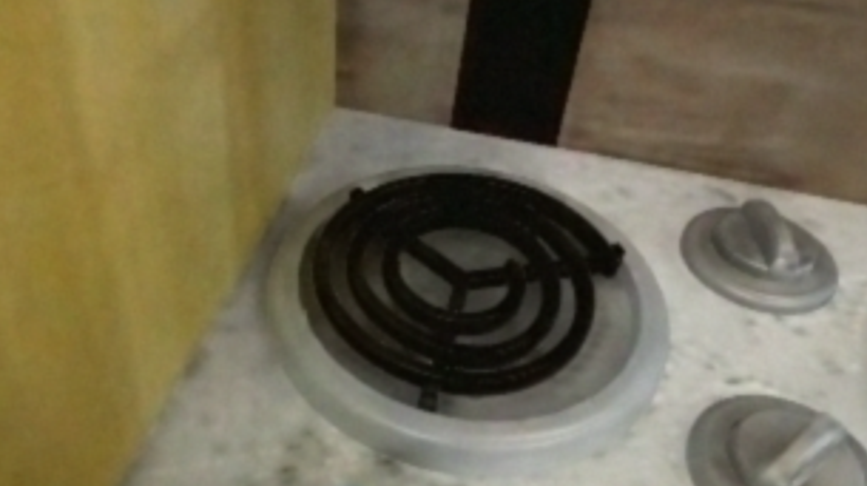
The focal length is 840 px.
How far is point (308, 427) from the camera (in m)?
0.251
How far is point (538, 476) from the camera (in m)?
0.240
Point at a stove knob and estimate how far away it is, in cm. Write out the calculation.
Position in the image: (780, 444)
Endpoints: (730, 466), (860, 466)
Span in the image = 860 - 730 = 130 px
Actual span ≈ 3.5 cm
Distance = focal length · actual span / span in the image = 840 · 3.5 / 130 = 22.6 cm
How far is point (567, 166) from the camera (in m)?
0.355
